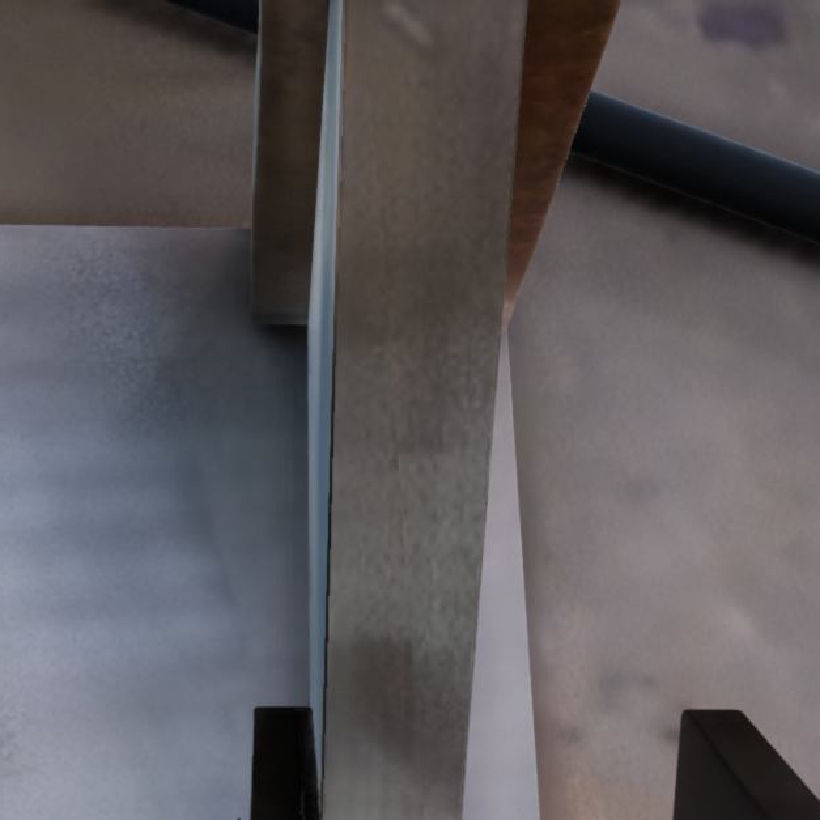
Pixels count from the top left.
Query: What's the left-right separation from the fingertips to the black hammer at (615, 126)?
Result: right: 50 mm
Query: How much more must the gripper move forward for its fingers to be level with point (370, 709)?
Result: 34 mm
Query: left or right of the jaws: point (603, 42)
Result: right
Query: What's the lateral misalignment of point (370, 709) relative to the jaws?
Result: left: 12 mm
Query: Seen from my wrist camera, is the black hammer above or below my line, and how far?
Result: up: 79 mm
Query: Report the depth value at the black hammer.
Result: 304 mm
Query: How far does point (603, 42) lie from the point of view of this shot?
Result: 205 mm
